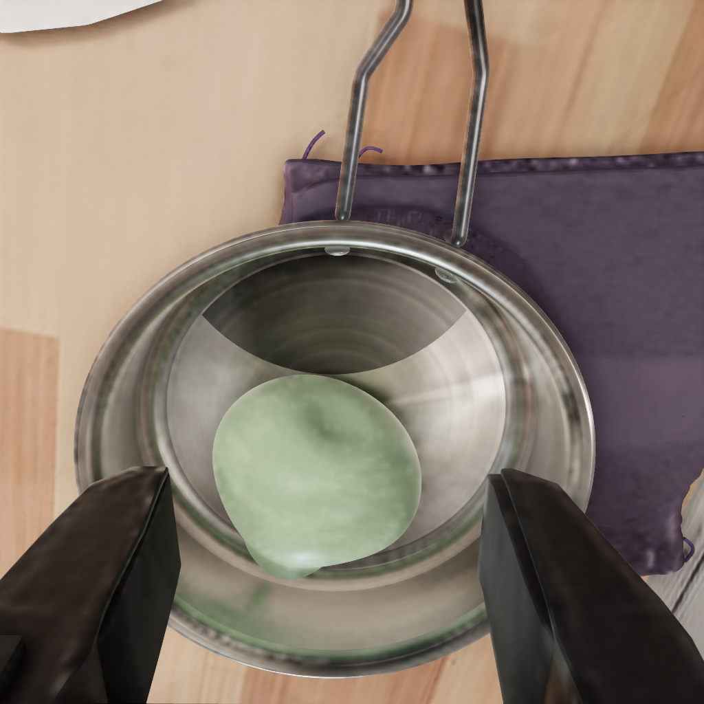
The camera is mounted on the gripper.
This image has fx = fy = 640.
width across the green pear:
3.8 centimetres
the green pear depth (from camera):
11.2 centimetres
